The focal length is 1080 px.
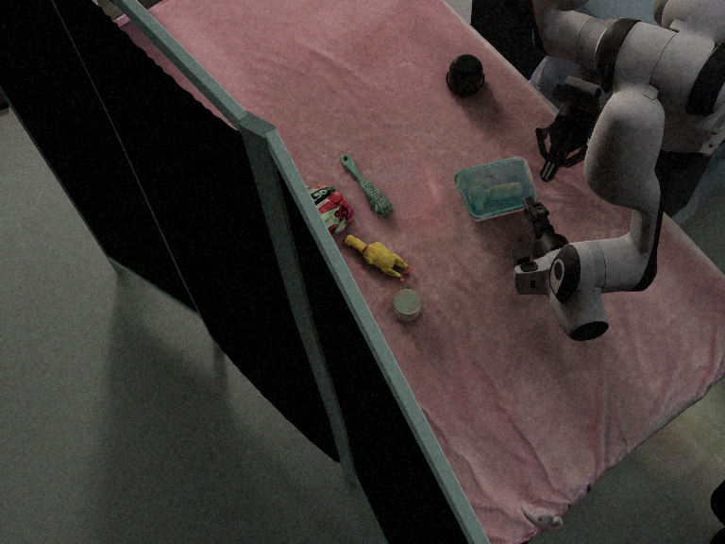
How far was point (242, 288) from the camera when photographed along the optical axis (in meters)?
1.808

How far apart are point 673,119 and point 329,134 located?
0.707m

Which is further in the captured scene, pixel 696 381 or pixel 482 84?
pixel 482 84

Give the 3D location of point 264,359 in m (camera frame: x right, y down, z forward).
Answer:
(-0.201, 0.179, 2.225)

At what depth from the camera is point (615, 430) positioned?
6.677 feet

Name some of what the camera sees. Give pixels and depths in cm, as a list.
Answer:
- green brush (382, 201): 221.5 cm
- black dice shaker (460, 75): 227.8 cm
- teal plastic box lid (478, 183): 220.0 cm
- yellow rubber chicken (377, 253): 215.7 cm
- round jar (406, 299): 211.1 cm
- folding screen (250, 225): 141.7 cm

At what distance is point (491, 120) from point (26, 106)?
0.954 metres

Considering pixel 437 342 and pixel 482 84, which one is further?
pixel 482 84

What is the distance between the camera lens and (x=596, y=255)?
1.884 meters

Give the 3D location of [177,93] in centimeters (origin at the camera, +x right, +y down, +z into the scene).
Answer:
(-20.8, -20.0, 121.8)

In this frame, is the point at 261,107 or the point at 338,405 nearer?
the point at 338,405

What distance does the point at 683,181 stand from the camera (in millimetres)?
2371

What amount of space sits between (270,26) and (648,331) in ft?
3.481

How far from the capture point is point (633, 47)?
1673 mm

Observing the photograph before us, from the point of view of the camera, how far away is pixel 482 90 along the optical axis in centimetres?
234.1

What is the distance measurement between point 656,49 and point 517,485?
82.5 centimetres

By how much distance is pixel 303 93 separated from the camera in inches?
92.75

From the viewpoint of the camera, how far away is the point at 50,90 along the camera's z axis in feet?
6.505
